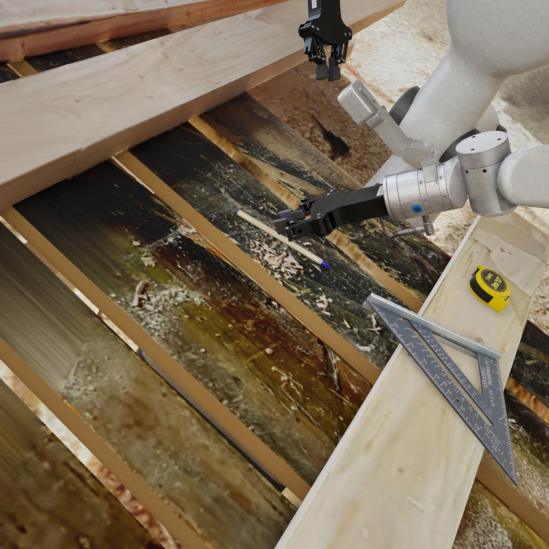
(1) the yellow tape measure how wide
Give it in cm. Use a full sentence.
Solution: Measured across, the yellow tape measure comes to 6.8 centimeters.
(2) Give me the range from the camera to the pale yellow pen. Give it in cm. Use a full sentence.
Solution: The pale yellow pen lies at roughly 97.1 centimeters from the camera.
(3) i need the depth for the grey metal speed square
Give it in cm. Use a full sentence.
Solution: From the lens, the grey metal speed square is about 87.8 centimeters away.
